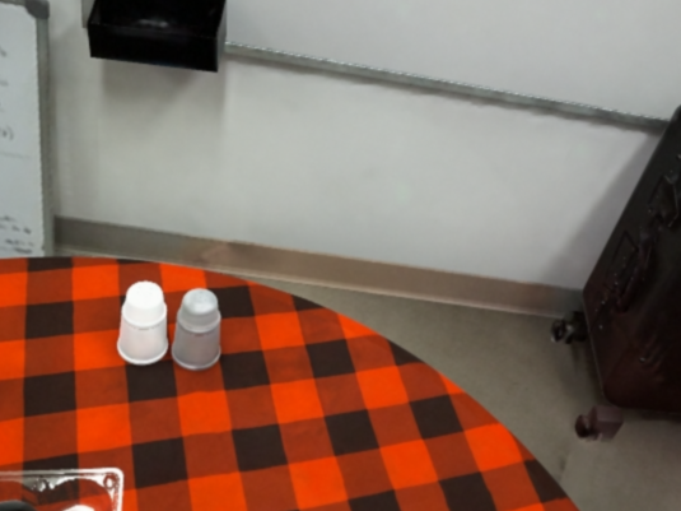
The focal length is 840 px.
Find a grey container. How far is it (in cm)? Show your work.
Location: (191, 345)
Edges: (175, 329), (220, 329)
Span in pixels = 220 − 175 = 45 px
Real span ≈ 3.7 cm
Distance = focal length × real span ÷ span in pixels = 840 × 3.7 ÷ 45 = 69.1 cm
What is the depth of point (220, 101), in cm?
155.0
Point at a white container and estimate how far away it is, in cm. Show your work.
Location: (141, 317)
Edges: (121, 323), (166, 323)
Span in pixels = 166 − 121 = 45 px
Real span ≈ 3.7 cm
Distance = focal length × real span ÷ span in pixels = 840 × 3.7 ÷ 45 = 69.1 cm
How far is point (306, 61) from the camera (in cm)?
147.2
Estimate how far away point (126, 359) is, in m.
0.73
